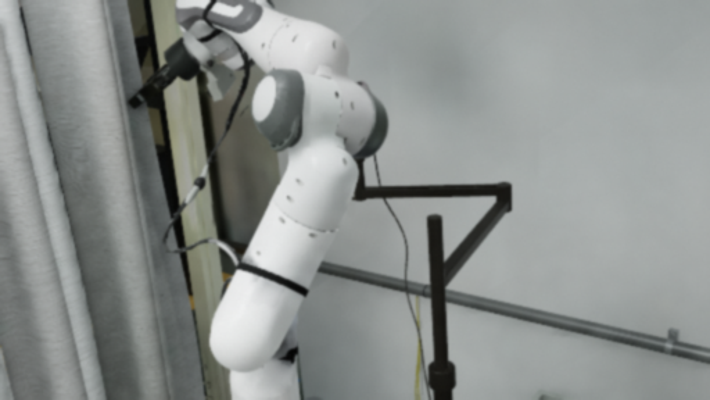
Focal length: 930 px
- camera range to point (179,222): 2.99 m
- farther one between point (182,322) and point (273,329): point (182,322)
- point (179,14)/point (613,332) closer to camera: point (179,14)
